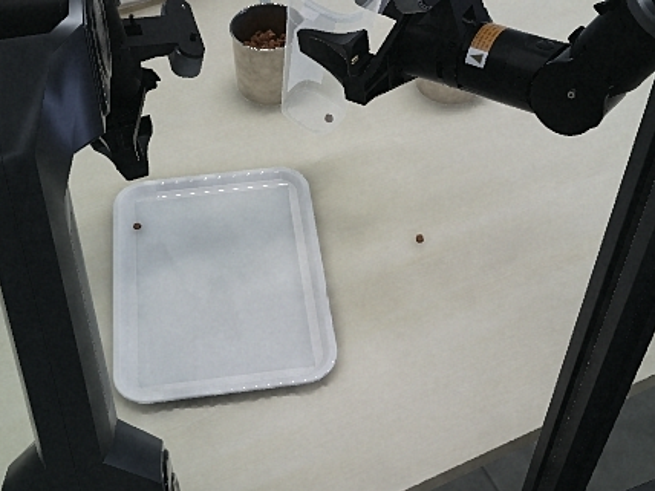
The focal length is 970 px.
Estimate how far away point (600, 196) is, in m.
0.98
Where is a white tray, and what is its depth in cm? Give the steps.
Location: (193, 260)
Edges: (113, 296), (322, 270)
Size in pixels = √((322 - 113)² + (296 - 270)²) = 211 px
Actual size ≈ 19.4 cm
Distance from the camera = focal length × actual size / size in pixels = 970 × 19.4 / 211 = 89.2 cm
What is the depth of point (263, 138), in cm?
103.4
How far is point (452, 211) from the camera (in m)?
0.97
